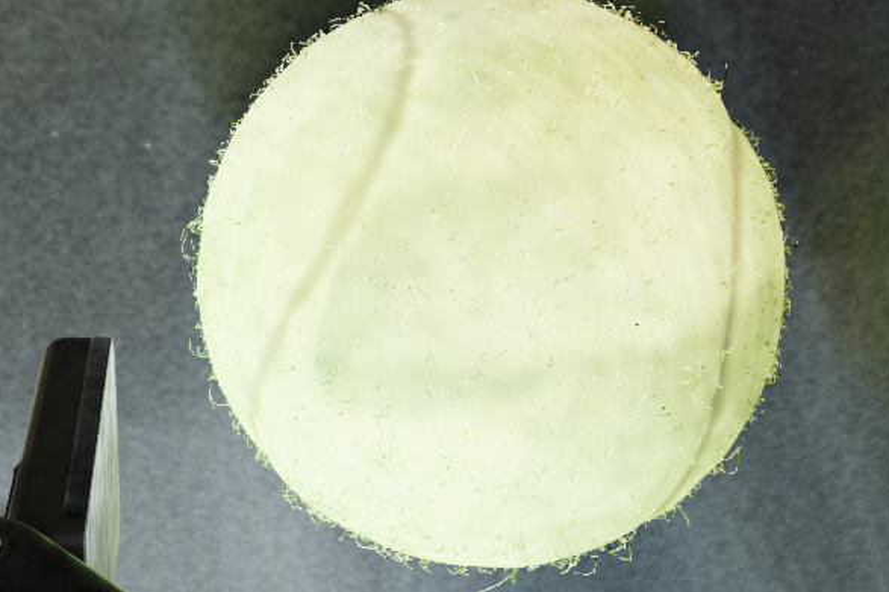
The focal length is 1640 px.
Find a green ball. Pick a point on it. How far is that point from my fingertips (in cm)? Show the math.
Where the fingertips would meet: pixel (530, 353), depth ≈ 17.2 cm
Green ball: pixel (535, 289), depth ≈ 16.2 cm
Ahead = object depth - fingertip depth = 16.2 - 17.2 = -1.0 cm
Right of the fingertips ≈ -0.1 cm
Down from the fingertips ≈ -0.7 cm
Total distance = √(ahead² + right² + down²) = √((-1.0)² + (-0.1)² + (-0.7)²) = 1.2 cm
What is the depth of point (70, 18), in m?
0.21
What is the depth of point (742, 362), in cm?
17.4
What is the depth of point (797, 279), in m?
0.24
